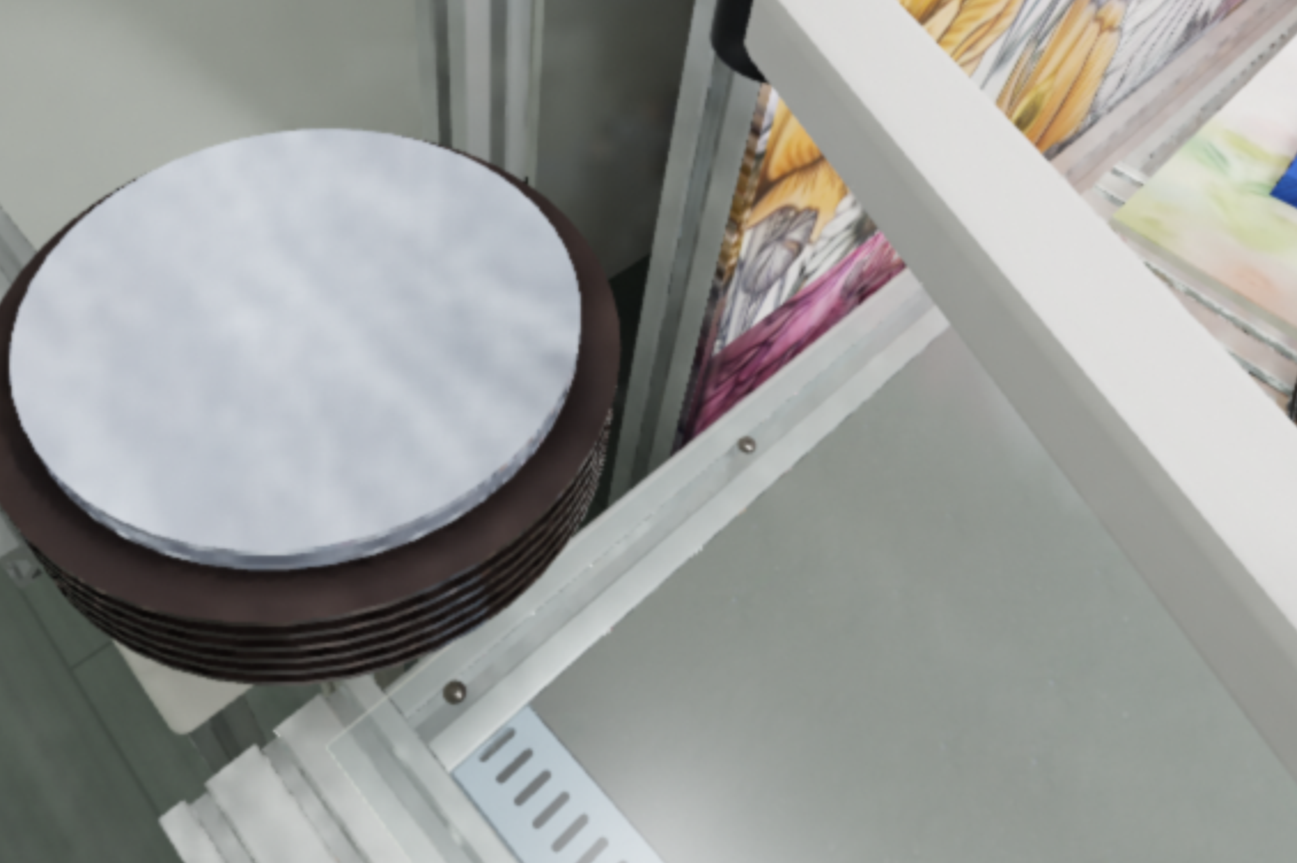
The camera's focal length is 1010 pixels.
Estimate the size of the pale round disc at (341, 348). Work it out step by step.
True size ≈ 17.8 cm
Edge pixels: (11, 348), (578, 348)
Apparent size = 578 - 11 = 567 px
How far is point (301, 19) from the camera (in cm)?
73.0
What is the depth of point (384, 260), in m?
0.373
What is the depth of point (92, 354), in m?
0.324
